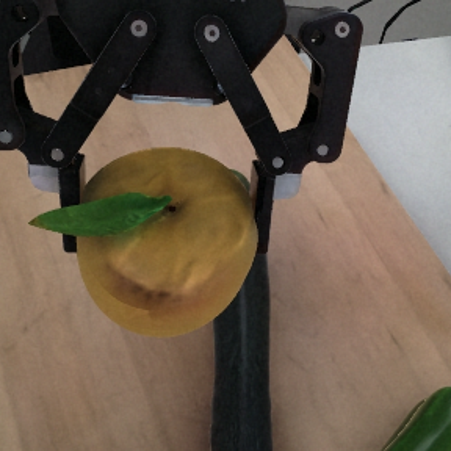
The yellow fruit has a depth from the camera of 24 cm.
The yellow fruit is approximately 8 cm in width.
